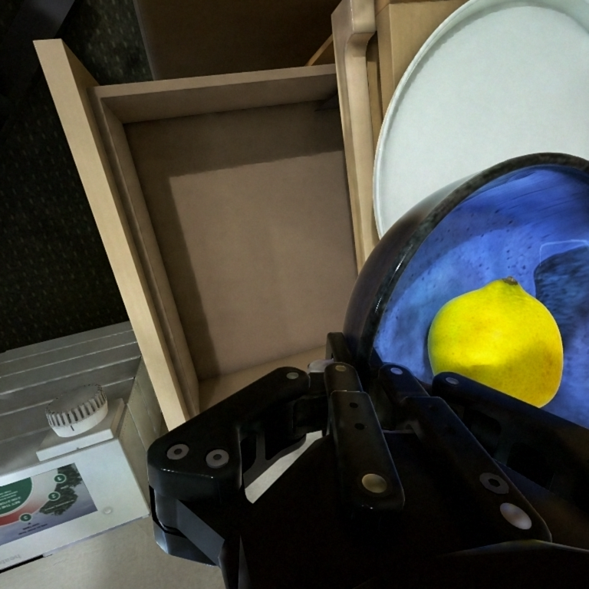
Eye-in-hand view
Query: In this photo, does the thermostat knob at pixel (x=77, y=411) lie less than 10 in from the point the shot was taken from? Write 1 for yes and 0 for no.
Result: 0
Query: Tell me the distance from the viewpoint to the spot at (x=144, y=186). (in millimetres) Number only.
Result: 376
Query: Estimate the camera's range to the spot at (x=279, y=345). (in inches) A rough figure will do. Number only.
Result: 19
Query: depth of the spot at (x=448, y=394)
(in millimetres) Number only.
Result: 113
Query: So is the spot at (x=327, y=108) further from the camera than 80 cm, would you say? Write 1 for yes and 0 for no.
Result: 0
